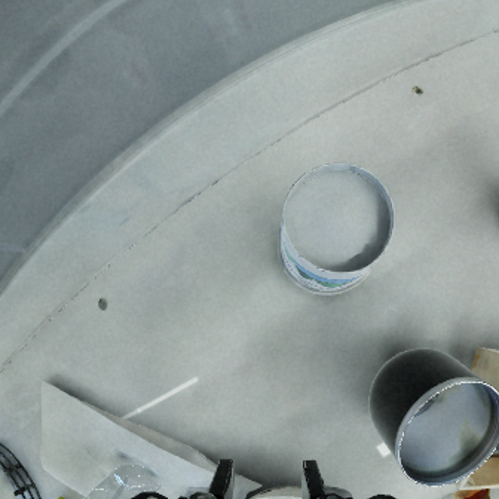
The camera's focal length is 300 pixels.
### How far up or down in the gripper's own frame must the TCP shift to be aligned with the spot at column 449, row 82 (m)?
0.344 up

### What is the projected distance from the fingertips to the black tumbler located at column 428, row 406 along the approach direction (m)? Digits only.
0.108

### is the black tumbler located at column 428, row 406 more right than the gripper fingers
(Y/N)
Y

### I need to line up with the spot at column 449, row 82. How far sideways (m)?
0.210 right

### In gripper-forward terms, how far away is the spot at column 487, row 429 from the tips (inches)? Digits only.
0.8

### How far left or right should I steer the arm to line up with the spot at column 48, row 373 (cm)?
30.0 left

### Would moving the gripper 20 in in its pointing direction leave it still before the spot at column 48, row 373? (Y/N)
N

